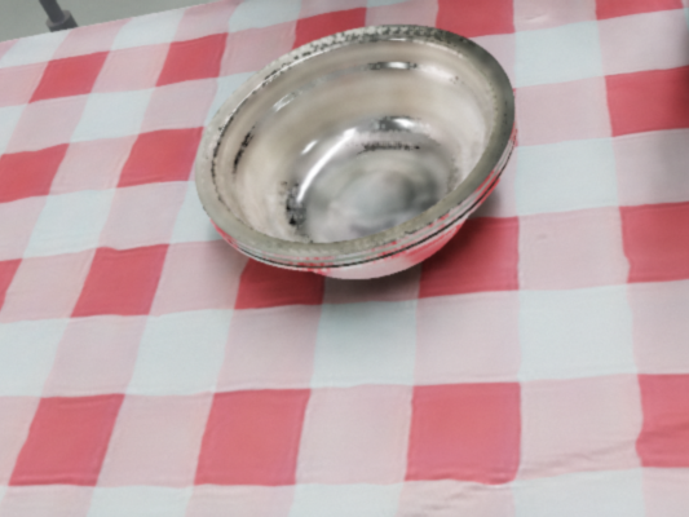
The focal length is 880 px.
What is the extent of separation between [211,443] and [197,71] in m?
0.24

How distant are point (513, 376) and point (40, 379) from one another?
0.664ft

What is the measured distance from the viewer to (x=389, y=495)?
30.4 cm

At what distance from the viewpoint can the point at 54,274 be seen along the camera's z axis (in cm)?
42.2

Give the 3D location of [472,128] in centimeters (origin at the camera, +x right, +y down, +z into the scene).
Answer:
(5.4, -5.5, 37.3)

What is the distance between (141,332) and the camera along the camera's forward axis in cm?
38.4

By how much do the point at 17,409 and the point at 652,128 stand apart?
0.978 feet

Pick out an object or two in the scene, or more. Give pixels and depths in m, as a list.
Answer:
- steel bowl (370, 268): 0.345 m

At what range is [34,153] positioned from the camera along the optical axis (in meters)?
0.49

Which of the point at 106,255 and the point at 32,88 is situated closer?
the point at 106,255

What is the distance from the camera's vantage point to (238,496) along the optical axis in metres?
0.32

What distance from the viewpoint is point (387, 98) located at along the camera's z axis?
0.41 metres

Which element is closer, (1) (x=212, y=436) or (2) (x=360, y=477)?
(2) (x=360, y=477)

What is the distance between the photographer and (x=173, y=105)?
48.3 cm

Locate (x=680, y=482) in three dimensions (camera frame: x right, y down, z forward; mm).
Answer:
(107, 72, 281)

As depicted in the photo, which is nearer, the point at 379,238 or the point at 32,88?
the point at 379,238

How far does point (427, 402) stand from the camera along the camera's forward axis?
32.6cm

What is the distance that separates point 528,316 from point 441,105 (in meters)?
0.11
